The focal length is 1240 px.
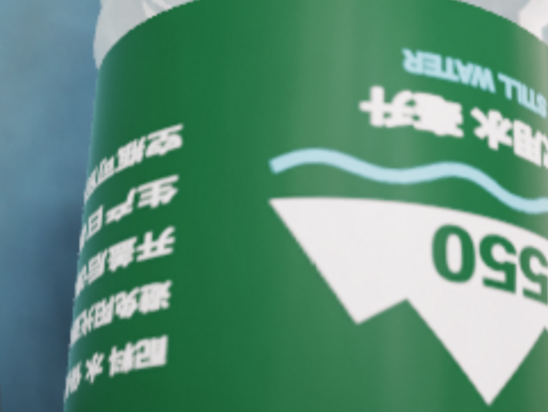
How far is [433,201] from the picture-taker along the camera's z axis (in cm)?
13.0

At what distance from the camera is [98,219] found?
0.144m

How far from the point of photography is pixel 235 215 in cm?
13.0

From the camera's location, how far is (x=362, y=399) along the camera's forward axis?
0.396 ft

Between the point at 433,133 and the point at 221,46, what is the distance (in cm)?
2.6

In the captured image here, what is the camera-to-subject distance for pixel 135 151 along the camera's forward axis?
14.1cm

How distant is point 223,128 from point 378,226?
0.020m

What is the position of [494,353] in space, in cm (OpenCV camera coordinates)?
(2.3, 1.5, 12.7)

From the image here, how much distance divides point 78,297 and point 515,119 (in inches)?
2.15

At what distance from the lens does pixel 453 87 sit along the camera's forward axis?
5.33 inches

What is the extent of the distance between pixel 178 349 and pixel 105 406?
1.1 centimetres

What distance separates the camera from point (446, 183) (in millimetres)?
131

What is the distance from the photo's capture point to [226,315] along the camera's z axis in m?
0.126

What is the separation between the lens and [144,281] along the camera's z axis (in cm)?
13.3

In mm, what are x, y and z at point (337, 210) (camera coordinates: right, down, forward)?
(7, 0, 128)

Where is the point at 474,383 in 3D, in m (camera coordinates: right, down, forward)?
(0.020, 0.018, 0.124)

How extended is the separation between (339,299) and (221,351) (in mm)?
13
